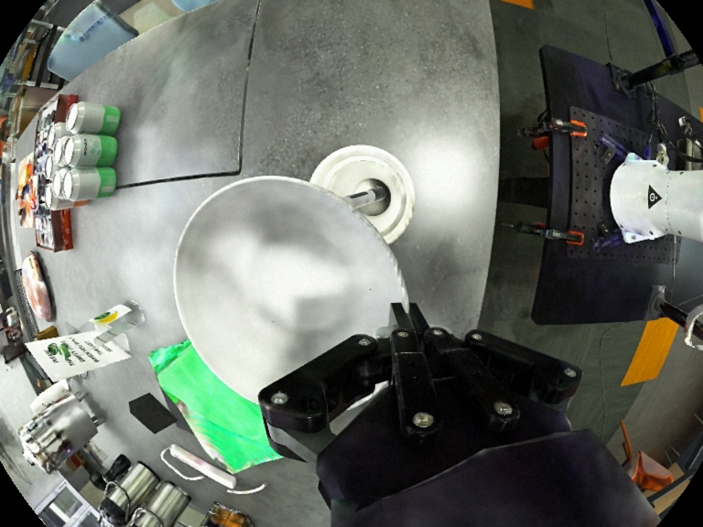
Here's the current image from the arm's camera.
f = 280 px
Of the two, the steel coffee urn at (x=83, y=427) and the point at (x=247, y=117), which one is farther back?
Answer: The steel coffee urn at (x=83, y=427).
Can you tell me whether the airpot at (x=137, y=492) or the point at (x=568, y=67) is closer to the camera?
Answer: The point at (x=568, y=67).
Determine whether the open box at (x=57, y=246) or the clear soap bottle at (x=104, y=332) is closer to the camera.
Answer: The clear soap bottle.
I want to know how far the green white can at (x=102, y=114) is from the camera.
Answer: 33.5 centimetres.
How far is the airpot at (x=137, y=492) from the point at (x=627, y=117)?
Answer: 202.6 centimetres.
Check whether the distance from the camera to the point at (x=297, y=78) exceeds 20 centimetres. Write 1 for yes and 0 for no.
Answer: 1
I want to know how far the point at (x=623, y=284) is from the camera.
Answer: 42.8 centimetres.
Farther one, the point at (x=221, y=426) or the point at (x=415, y=117)?
Answer: The point at (x=221, y=426).
